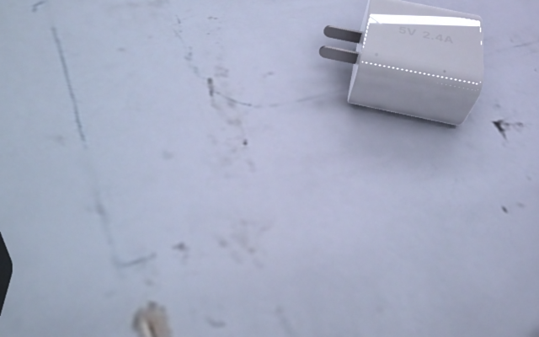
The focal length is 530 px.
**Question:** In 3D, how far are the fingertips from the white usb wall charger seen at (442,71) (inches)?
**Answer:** My estimate: 5.6 in.

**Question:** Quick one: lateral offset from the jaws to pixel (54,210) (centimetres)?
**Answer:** Something like 8.1 cm to the left.

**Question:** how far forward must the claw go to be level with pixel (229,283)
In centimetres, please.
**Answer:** Pixel (229,283) is 5.7 cm ahead.

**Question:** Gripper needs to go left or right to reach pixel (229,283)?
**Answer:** That's left.

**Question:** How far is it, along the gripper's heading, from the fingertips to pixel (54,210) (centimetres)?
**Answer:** Close to 8.0 cm.

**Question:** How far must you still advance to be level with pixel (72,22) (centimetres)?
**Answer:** Close to 17.4 cm.

